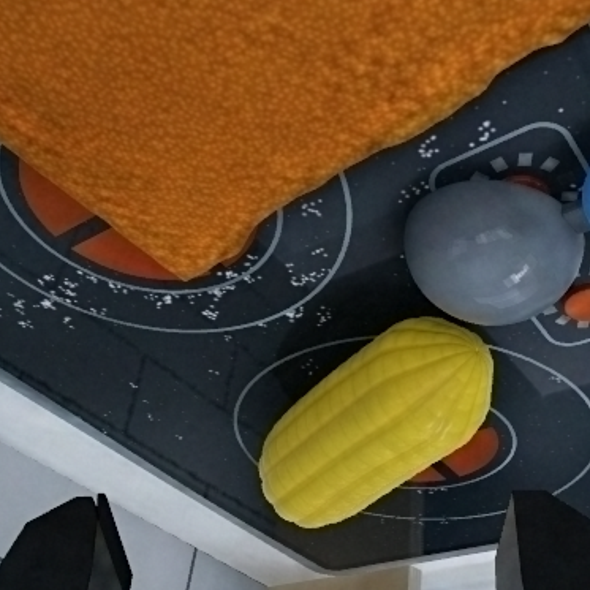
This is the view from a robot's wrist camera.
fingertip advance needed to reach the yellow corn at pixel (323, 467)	5.5 cm.
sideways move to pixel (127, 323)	5.0 cm to the left.
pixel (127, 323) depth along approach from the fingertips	8.5 cm.
